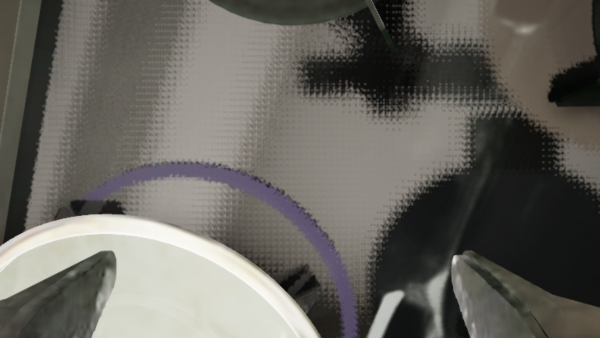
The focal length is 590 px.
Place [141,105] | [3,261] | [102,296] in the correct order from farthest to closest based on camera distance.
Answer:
[141,105], [3,261], [102,296]

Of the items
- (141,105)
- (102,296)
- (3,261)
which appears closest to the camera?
(102,296)

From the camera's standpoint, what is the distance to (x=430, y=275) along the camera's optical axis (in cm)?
29.8

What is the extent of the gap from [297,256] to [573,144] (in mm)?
143

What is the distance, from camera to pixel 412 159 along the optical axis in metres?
0.284

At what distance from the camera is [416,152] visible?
0.929 feet

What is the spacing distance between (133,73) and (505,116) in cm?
18.0

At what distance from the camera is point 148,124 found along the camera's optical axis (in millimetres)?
297

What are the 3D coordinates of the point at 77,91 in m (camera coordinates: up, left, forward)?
(0.039, 0.112, 0.298)

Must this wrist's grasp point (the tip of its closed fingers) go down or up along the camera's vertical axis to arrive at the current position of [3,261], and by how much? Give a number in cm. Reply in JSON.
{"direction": "down", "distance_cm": 2.3}

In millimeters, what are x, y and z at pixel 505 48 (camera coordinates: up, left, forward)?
(54, -93, 266)

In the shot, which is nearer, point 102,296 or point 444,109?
point 102,296

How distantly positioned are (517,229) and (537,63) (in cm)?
7.9

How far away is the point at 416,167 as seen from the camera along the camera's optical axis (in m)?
0.285

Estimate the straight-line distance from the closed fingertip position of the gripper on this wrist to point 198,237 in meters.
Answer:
0.136

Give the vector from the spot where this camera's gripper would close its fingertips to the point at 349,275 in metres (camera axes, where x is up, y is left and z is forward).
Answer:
(-0.036, -0.029, 0.180)

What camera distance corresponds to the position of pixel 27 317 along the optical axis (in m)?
0.083

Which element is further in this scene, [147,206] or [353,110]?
[147,206]

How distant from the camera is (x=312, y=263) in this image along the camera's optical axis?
30.5 cm

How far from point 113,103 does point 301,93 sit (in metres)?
0.096

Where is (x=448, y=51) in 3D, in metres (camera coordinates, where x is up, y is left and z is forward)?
(0.054, -0.068, 0.270)

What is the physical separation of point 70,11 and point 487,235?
23.1 centimetres

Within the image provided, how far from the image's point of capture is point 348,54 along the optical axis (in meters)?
0.276

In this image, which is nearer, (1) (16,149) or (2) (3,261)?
(2) (3,261)

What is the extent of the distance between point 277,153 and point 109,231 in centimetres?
8.7

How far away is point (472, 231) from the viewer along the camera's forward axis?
28.9cm

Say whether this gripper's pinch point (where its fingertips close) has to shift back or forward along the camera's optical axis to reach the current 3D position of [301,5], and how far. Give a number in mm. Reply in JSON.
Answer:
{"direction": "forward", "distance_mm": 147}
